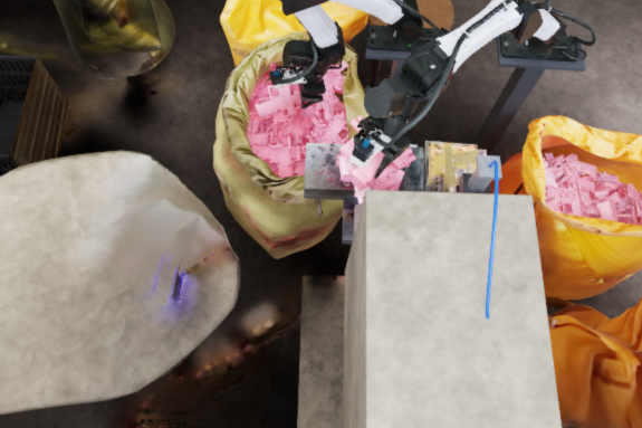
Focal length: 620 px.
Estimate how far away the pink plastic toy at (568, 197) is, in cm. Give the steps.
Actual size ≈ 13.7 cm
Opposite edges: (546, 194), (590, 200)
Apparent size = √((590 − 546)² + (200 − 194)²) = 44 px
Depth = focal length × actual size ÷ apparent size = 620 × 13.7 ÷ 44 = 193.0 cm
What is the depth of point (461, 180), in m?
1.161
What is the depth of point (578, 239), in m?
1.690
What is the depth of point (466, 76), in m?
2.569
